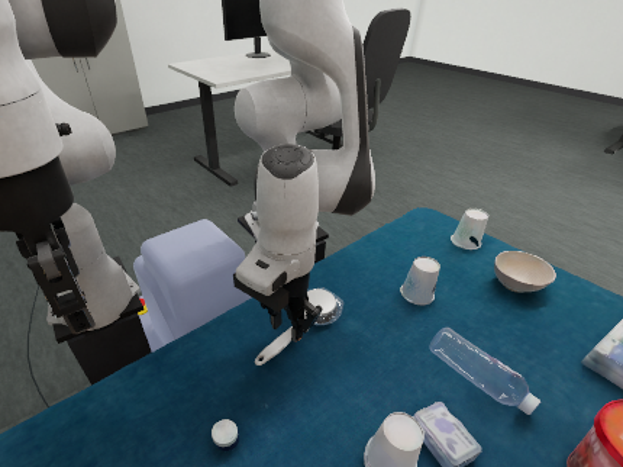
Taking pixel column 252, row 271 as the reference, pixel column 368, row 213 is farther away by 2.06 meters.
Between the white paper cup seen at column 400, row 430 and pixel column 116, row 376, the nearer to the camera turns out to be the white paper cup seen at column 400, row 430.
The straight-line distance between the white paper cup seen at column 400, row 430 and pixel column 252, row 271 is 0.29 meters.
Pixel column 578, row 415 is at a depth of 0.63 meters.
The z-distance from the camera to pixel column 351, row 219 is 2.51 meters.
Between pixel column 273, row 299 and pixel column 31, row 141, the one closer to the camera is pixel column 31, row 141.
